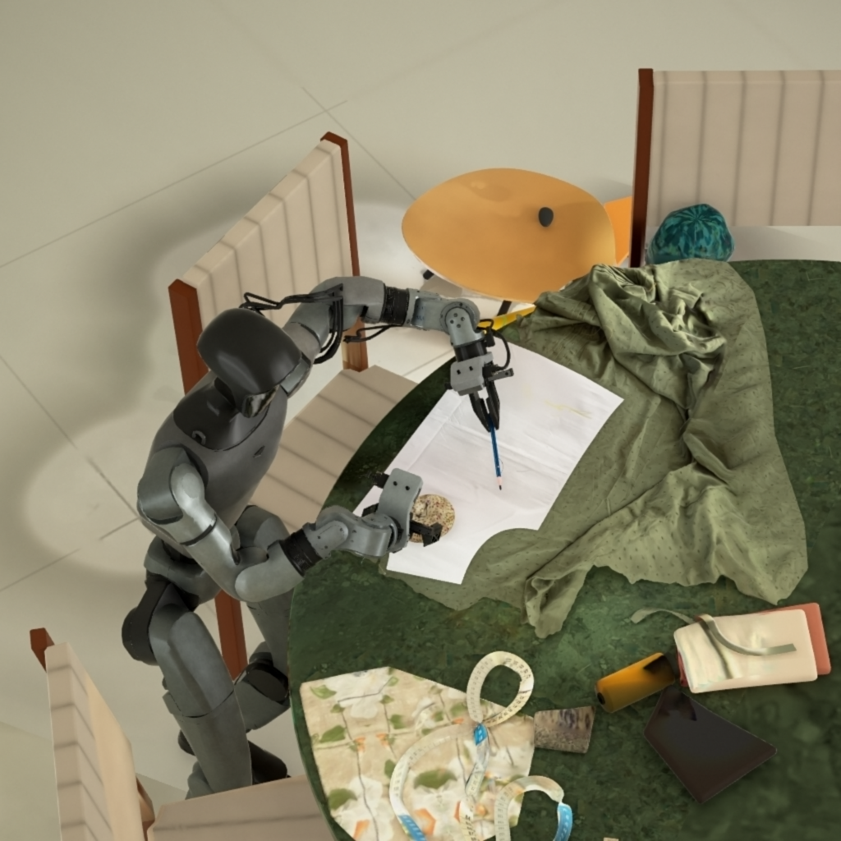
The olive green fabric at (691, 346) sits 4.74 m from the camera.
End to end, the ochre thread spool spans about 0.13 m.
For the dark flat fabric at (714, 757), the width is 0.16 m.
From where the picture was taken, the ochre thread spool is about 4.31 m away.
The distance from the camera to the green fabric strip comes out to 4.35 m.
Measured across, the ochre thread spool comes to 0.05 m.
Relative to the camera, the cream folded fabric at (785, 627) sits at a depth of 4.36 m.
